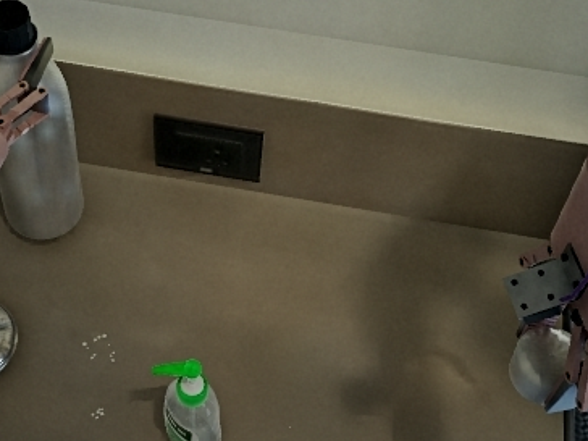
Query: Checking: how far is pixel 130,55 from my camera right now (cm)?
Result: 109.2 cm
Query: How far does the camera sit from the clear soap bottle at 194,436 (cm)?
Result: 99.6 cm
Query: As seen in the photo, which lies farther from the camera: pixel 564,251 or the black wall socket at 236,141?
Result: the black wall socket at 236,141
